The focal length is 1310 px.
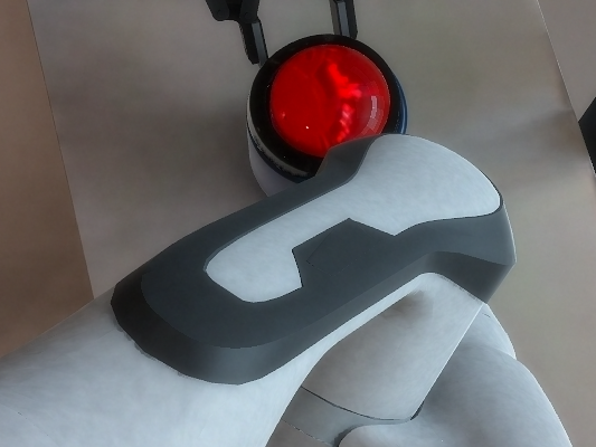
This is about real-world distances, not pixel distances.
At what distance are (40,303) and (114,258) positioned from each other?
0.77 metres

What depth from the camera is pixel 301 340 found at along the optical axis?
45.6cm

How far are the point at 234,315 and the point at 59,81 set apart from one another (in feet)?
1.93

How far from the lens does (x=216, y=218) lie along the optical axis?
965mm

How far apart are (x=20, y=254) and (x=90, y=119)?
2.510 ft

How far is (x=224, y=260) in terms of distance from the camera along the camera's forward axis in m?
0.47

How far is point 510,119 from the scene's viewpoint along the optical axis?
3.263 ft

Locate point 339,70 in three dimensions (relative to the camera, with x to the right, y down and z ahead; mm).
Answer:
(27, -99, 855)

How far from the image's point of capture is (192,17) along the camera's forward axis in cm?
100.7

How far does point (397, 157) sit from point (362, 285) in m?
0.10

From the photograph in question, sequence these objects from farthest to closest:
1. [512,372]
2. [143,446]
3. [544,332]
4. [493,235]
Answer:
1. [544,332]
2. [512,372]
3. [493,235]
4. [143,446]

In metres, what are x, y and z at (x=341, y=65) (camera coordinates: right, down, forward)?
(0.028, -0.103, 0.858)

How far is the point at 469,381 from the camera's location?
636mm

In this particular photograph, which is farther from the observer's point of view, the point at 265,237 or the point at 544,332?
the point at 544,332

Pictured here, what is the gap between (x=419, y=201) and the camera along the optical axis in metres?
0.56

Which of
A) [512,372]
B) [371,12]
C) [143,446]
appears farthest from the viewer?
[371,12]

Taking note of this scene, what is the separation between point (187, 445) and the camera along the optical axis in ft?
1.37

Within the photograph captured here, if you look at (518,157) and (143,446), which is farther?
(518,157)

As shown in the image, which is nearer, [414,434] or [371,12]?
[414,434]

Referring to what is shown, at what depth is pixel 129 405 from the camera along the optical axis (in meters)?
0.41

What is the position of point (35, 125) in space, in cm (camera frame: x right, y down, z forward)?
(-35.1, -13.1, 175.7)

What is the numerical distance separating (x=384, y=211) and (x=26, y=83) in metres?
1.31

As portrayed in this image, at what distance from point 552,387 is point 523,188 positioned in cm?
15.0
